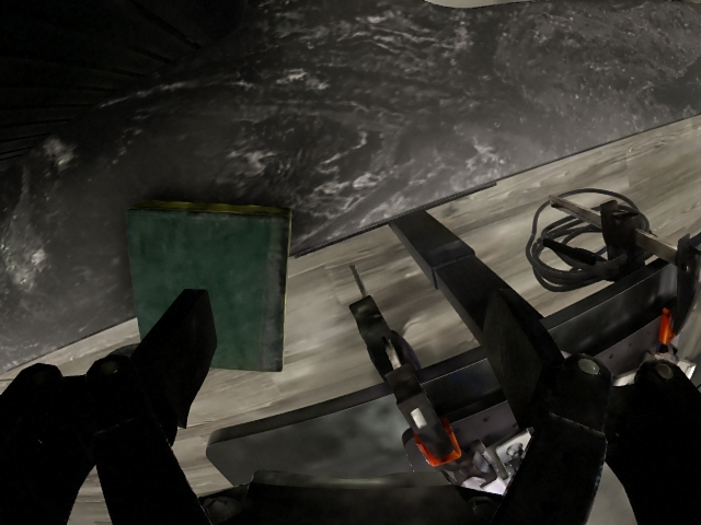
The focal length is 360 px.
Operator: is the camera less than 200 mm away from the spot at <137, 183>
True or false?
Robot: true
Operator: Say the depth of the spot at <75, 232>. I need it in mm. Answer in a sentence.
Robot: The estimated depth of the spot at <75, 232> from the camera is 150 mm.
Operator: Camera distance of the spot at <3, 161> in mm? Answer in a sentence.
Robot: The distance from the camera to the spot at <3, 161> is 80 mm.
Operator: For this photo, is the spot at <492, 129> or the spot at <597, 510> closer to the camera? Answer in a sentence.
Robot: Comparing the spot at <492, 129> and the spot at <597, 510>, the smaller distance from the camera belongs to the spot at <492, 129>.
Operator: At what distance from the camera does the spot at <290, 199> appear in mm? Answer in a sentence.
Robot: The spot at <290, 199> is at a depth of 159 mm.
Operator: distance camera the spot at <565, 279>
I need it in mm. Answer in a sentence.
Robot: The range from the camera to the spot at <565, 279> is 324 mm.
